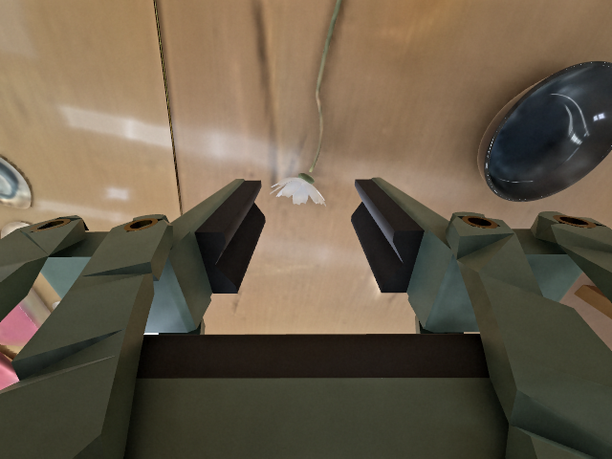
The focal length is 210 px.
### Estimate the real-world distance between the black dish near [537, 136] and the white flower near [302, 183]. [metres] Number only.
0.192

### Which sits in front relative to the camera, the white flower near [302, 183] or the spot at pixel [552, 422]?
spot at pixel [552, 422]

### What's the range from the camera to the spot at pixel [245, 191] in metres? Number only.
0.082

